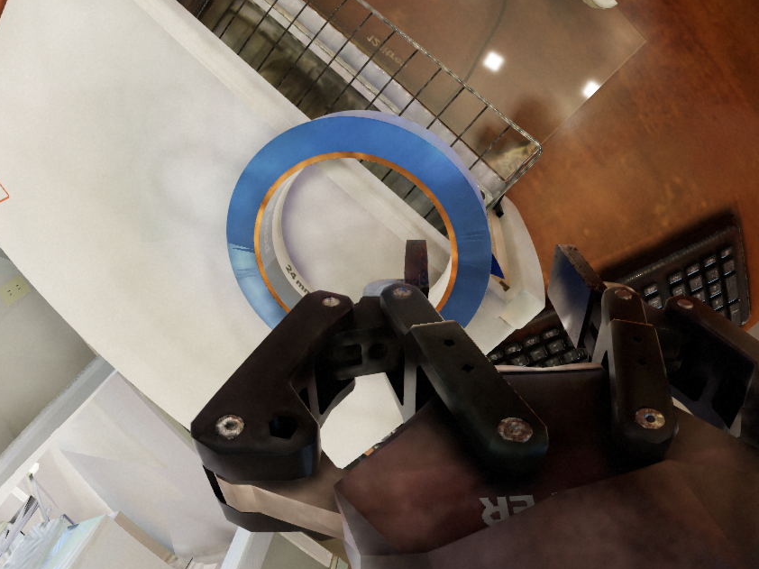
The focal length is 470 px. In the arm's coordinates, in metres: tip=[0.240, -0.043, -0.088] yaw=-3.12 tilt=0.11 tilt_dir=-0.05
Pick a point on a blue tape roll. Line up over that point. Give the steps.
Blue tape roll: pixel (252, 269)
Spot straight below the gripper: (486, 257)
Gap right in the picture ≈ -0.095 m
Gap up in the picture ≈ -0.013 m
Picture right, in the arm's axes = (cos(yaw), sin(yaw)) = (cos(-3.12), sin(-3.12)) = (-1.000, -0.022)
Picture up, in the arm's axes = (-sin(yaw), cos(yaw)) = (0.022, -1.000)
Move = gap right · picture right + gap up · picture up = -0.095 · (-1.000, -0.022) + (-0.013) · (0.022, -1.000) = (0.095, 0.015) m
Goal = tip + move = (0.240, -0.043) + (0.095, 0.015) = (0.335, -0.028) m
Distance to move = √(0.095² + 0.015²) = 0.096 m
Lined up already (within 0.02 m)? 0.096 ≥ 0.02, so no
